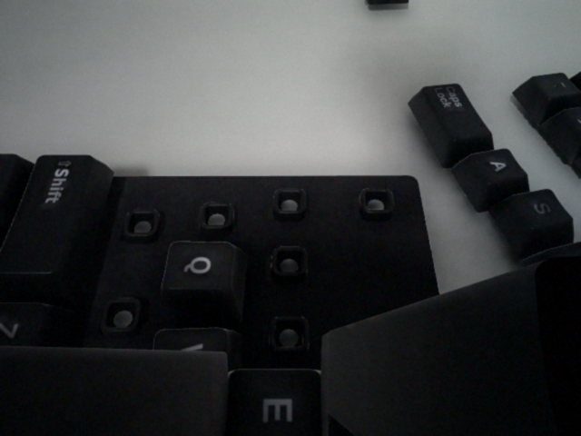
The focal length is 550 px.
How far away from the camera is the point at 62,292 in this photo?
120mm

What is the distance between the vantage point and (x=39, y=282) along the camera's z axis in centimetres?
11.9

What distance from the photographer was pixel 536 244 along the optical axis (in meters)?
0.152

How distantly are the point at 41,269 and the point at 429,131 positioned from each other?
0.404 feet

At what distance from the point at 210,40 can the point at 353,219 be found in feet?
0.368

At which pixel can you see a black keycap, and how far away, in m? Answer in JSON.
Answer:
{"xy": [543, 225], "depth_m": 0.149}

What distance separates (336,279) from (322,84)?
0.315 feet

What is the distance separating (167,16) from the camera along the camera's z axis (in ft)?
0.740

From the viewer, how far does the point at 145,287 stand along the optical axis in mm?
132

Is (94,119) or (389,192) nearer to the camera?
(389,192)

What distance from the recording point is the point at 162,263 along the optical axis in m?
0.136

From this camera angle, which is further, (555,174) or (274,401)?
(555,174)

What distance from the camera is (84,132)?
0.593 ft

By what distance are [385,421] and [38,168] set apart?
0.410 ft

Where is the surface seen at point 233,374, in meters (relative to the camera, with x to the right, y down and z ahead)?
(-0.009, 0.024, 0.084)

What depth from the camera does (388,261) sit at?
136mm

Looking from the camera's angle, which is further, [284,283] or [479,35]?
[479,35]

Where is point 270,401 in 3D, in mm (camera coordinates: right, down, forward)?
(-3, 27, 82)
